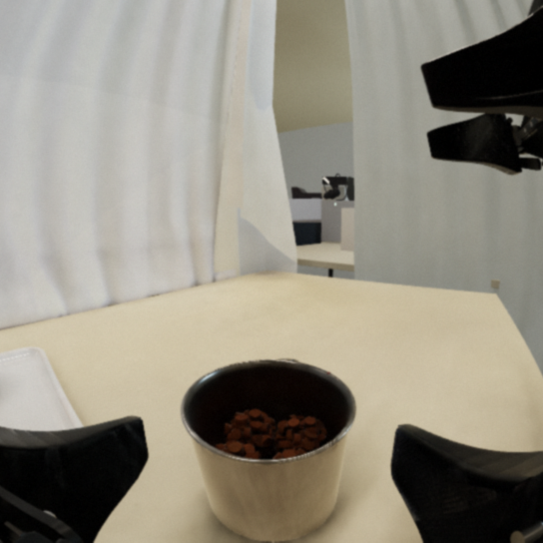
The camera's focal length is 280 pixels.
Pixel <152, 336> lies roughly 335 millimeters from the fingertips.
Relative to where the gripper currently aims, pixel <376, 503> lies 61 millimeters right and 70 millimeters down.
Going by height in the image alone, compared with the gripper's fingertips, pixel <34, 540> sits lower.
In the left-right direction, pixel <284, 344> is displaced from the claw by 1 millimeter right.
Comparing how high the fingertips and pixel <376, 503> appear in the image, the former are higher.
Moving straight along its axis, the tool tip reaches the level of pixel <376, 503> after 38 millimeters.
